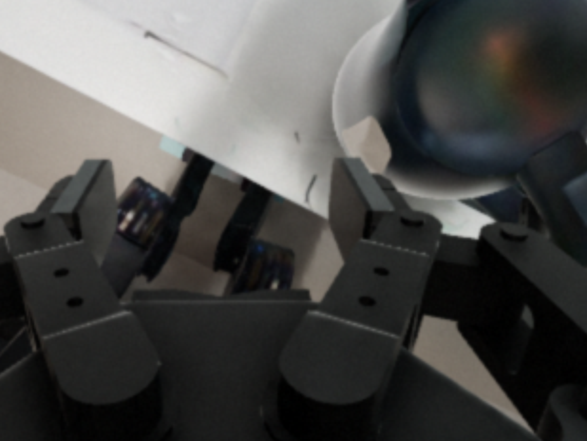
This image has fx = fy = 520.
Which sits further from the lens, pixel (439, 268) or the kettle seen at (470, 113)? The kettle seen at (470, 113).
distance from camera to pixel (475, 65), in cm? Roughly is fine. 30 cm.
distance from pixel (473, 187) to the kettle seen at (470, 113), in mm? 63 mm.
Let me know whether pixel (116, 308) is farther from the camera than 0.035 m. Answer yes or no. Yes.
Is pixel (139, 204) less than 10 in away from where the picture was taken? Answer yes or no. No.
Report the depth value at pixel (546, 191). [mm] 323 mm.
